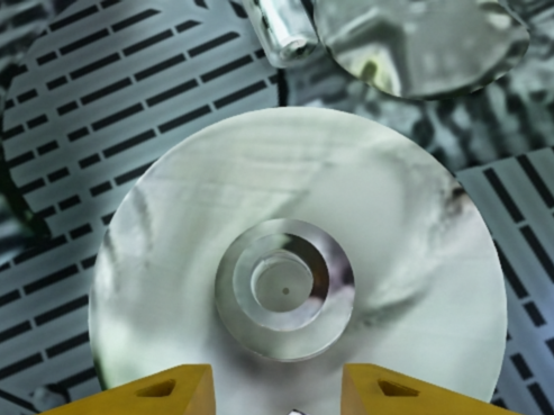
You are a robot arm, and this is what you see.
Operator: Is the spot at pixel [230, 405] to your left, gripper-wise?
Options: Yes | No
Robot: Yes
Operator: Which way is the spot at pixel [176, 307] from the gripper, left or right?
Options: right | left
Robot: left
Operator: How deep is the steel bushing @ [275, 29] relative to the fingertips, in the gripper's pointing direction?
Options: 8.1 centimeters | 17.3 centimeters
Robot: 17.3 centimeters
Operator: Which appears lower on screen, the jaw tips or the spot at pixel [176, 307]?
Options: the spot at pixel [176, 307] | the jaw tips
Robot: the jaw tips
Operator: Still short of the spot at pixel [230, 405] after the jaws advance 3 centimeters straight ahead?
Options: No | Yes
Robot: Yes
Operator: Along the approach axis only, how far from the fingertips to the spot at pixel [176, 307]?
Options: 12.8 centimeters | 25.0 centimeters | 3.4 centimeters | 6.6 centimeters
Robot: 6.6 centimeters
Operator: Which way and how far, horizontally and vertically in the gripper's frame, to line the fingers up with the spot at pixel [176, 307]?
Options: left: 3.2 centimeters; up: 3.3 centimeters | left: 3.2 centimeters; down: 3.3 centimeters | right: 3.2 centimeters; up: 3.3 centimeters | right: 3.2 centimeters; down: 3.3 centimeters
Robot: left: 3.2 centimeters; down: 3.3 centimeters
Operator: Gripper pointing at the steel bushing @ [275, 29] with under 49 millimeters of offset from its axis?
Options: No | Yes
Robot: Yes
